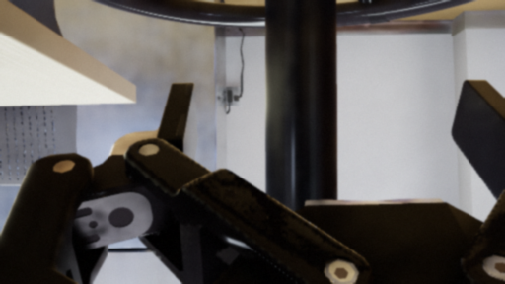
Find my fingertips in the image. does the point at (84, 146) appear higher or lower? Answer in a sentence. The point at (84, 146) is lower in the image.
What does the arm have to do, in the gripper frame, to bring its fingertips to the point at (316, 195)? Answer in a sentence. The hand-frame displacement from the fingertips to the point at (316, 195) is 0.8 centimeters right, 7.3 centimeters down and 3.4 centimeters forward.
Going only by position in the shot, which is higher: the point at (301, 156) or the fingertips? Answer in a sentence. In the shot, the fingertips appear higher than the point at (301, 156).
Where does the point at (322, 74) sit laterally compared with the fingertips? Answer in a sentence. The lateral shift required before the jaws line up with the point at (322, 74) is 1.2 centimeters right.
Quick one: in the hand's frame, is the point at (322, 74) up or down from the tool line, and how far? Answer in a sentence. For the arm to point straight at the point at (322, 74), its up/down shift in the gripper's own frame is 2.4 centimeters down.
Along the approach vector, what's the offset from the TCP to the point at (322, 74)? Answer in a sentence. In the gripper's forward direction, the gap from the tips to the point at (322, 74) measures 6.8 centimeters.
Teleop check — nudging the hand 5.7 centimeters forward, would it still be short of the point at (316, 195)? No.
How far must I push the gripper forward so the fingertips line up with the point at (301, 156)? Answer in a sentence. Depth-wise, along the approach, the point at (301, 156) lies in front of the fingers by 4.4 centimeters.
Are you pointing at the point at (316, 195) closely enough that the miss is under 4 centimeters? No.
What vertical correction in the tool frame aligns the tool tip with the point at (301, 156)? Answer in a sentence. In the gripper frame, the vertical correction needed to align with the point at (301, 156) is 5.7 centimeters down.
